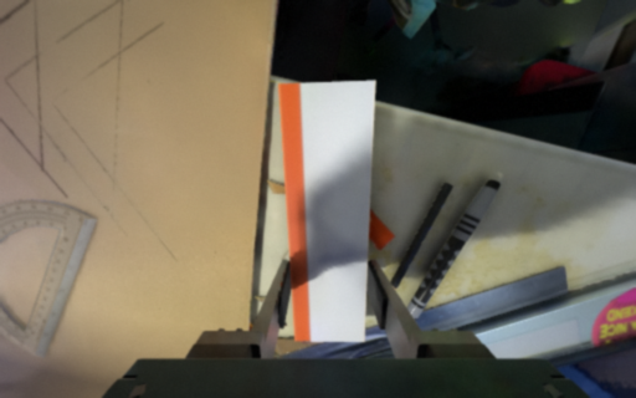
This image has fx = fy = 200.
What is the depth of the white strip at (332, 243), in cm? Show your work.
True size ≈ 19.4 cm
Endpoints: (327, 82), (336, 341)
Size in pixels = √((336 − 327)² + (341 − 82)²) = 259 px
Depth = focal length × true size / size in pixels = 200 × 19.4 / 259 = 15.0 cm
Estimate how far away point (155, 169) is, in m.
0.15
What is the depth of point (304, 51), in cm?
66.4
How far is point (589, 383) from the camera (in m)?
0.18
